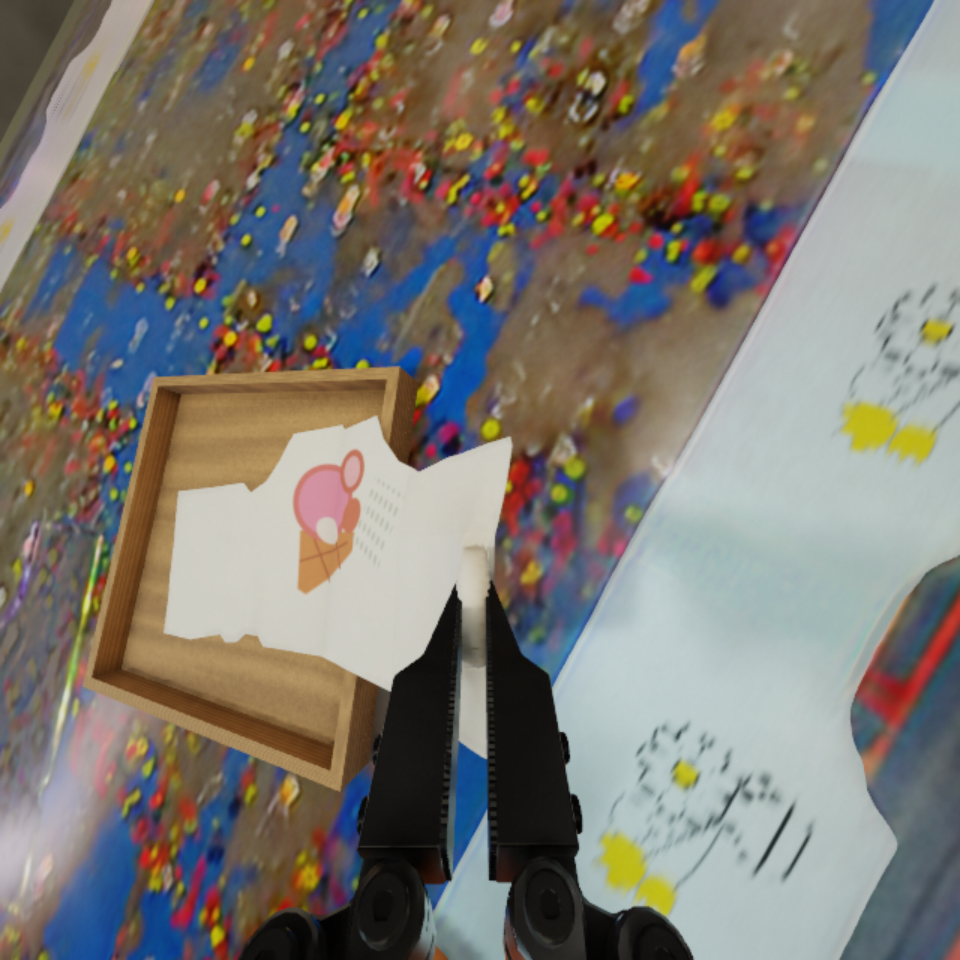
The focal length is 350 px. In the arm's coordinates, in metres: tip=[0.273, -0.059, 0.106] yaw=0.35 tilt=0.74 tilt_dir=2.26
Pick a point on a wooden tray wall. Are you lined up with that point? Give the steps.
Wooden tray wall: at (308, 378)
Spot straight below the gripper: (525, 558)
Gap right in the picture ≈ -0.141 m
Gap up in the picture ≈ 0.118 m
Picture right, in the arm's axes = (cos(yaw), sin(yaw)) = (cos(0.35), sin(0.35)) = (0.939, 0.343)
Picture up, in the arm's axes = (-sin(yaw), cos(yaw)) = (-0.343, 0.939)
Move = gap right · picture right + gap up · picture up = -0.141 · (0.939, 0.343) + 0.118 · (-0.343, 0.939) = (-0.173, 0.062) m
Goal = tip + move = (0.273, -0.059) + (-0.173, 0.062) = (0.100, 0.003) m
Length of the move = √((-0.173)² + 0.062²) = 0.184 m
Lined up (within 0.02 m)? 0.184 ≥ 0.02, so no
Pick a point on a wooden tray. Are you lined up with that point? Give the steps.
Wooden tray: at (267, 425)
Spot straight below the gripper: (525, 558)
Gap right in the picture ≈ -0.193 m
Gap up in the picture ≈ 0.095 m
Picture right, in the arm's axes = (cos(yaw), sin(yaw)) = (cos(0.35), sin(0.35)) = (0.939, 0.343)
Picture up, in the arm's axes = (-sin(yaw), cos(yaw)) = (-0.343, 0.939)
Move = gap right · picture right + gap up · picture up = -0.193 · (0.939, 0.343) + 0.095 · (-0.343, 0.939) = (-0.214, 0.023) m
Goal = tip + move = (0.273, -0.059) + (-0.214, 0.023) = (0.059, -0.036) m
Length of the move = √((-0.214)² + 0.023²) = 0.215 m
Lined up (within 0.02 m)? 0.215 ≥ 0.02, so no
